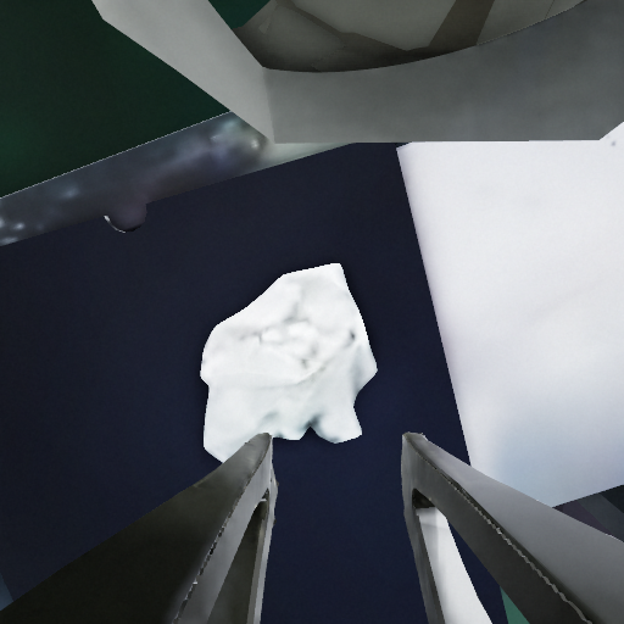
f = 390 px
the grey conveyor rail near (132, 168) depth from viewpoint - 0.27 m
the point at (7, 513) vs the point at (254, 494) nearer - the point at (254, 494)
closer to viewer the point at (285, 577) vs the point at (326, 111) - the point at (326, 111)
the white rag near (294, 350) depth estimate - 0.28 m
